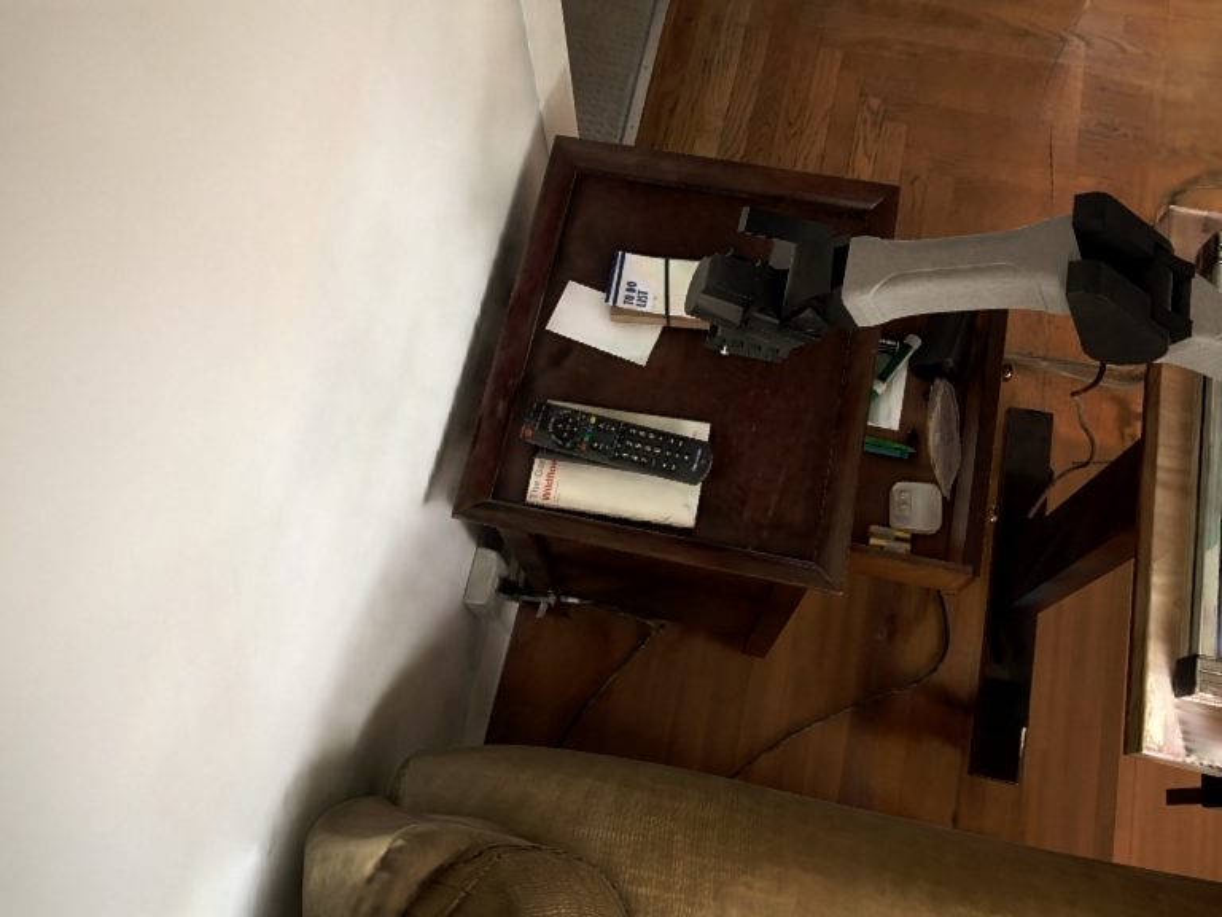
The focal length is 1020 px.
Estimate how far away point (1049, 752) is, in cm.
165.3
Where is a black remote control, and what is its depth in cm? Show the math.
Position in the image: (568, 437)
Edges: (525, 419), (711, 466)
Span in pixels = √((711 − 525)² + (466 − 419)²) = 192 px
True span ≈ 21.1 cm
Depth = focal length × true span ÷ span in pixels = 1020 × 21.1 ÷ 192 = 112.1 cm
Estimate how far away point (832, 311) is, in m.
0.891
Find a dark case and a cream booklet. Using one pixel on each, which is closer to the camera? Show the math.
Dark case: at (950, 333), depth ≈ 125.9 cm
Cream booklet: at (600, 491), depth ≈ 113.4 cm
Comparison: 113.4 < 125.9
Closer: cream booklet
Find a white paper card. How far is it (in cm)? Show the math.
Position in the image: (575, 320)
Edges: (557, 304), (655, 341)
Span in pixels = √((655 − 557)² + (341 − 304)²) = 105 px
True span ≈ 12.8 cm
Depth = focal length × true span ÷ span in pixels = 1020 × 12.8 ÷ 105 = 124.3 cm
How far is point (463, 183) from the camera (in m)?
1.057
